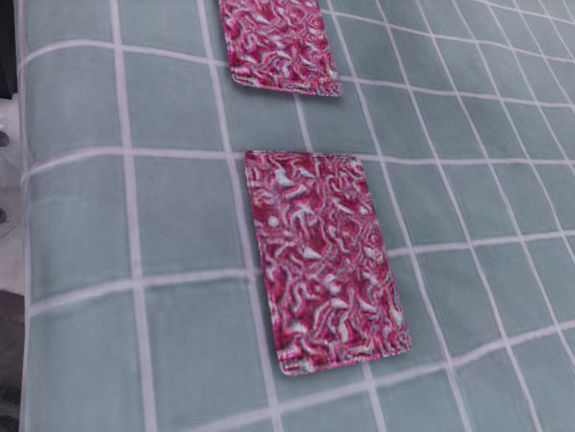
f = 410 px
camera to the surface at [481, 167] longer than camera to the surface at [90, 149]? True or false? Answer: True.
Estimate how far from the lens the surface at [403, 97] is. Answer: ~0.22 meters.
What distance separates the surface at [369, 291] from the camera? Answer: ~0.16 meters.
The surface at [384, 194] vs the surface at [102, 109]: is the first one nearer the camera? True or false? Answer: False.
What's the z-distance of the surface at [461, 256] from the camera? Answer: ~0.19 meters.
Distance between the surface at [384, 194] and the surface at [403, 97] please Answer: ~0.07 meters.
